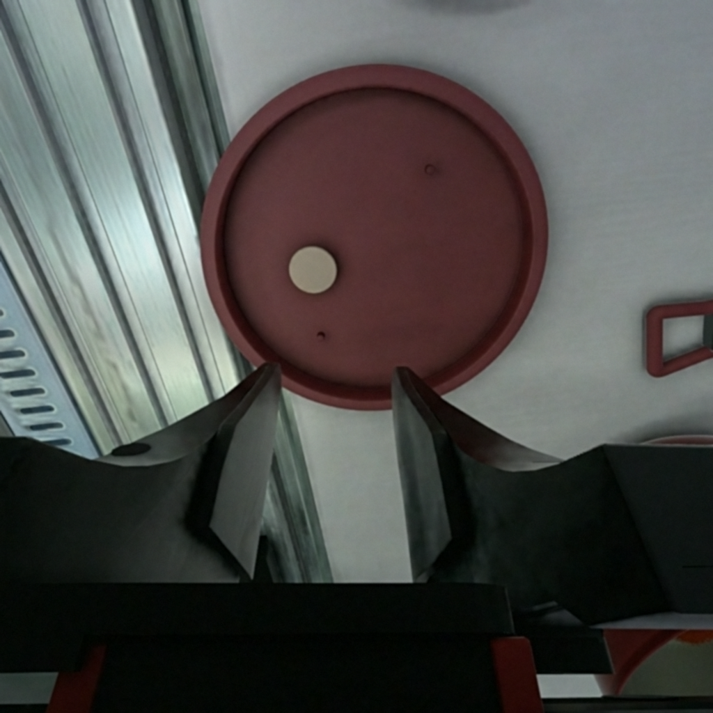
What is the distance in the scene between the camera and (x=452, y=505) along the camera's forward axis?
8.4 centimetres

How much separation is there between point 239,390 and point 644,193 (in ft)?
0.619

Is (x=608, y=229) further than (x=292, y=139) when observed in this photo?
Yes

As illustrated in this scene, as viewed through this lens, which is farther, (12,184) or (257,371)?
(12,184)

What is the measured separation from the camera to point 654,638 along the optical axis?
177mm

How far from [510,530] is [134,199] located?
19.1 centimetres

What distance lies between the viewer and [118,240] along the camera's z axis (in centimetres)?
19.2

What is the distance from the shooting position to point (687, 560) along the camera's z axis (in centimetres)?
3.3

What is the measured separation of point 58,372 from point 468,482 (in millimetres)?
225

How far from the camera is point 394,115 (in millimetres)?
171

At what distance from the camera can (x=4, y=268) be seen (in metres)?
0.196

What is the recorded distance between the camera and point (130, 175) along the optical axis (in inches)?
7.06

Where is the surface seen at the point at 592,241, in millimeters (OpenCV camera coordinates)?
(107, -52, 197)

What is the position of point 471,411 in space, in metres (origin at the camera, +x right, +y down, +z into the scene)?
(0.063, 0.030, 0.240)

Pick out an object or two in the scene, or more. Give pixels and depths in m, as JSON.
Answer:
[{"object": "red round lid", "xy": [349, 230], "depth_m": 0.191}]

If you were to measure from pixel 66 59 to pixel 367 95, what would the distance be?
0.367 feet

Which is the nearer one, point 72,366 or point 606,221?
point 606,221

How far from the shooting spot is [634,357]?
0.740 feet
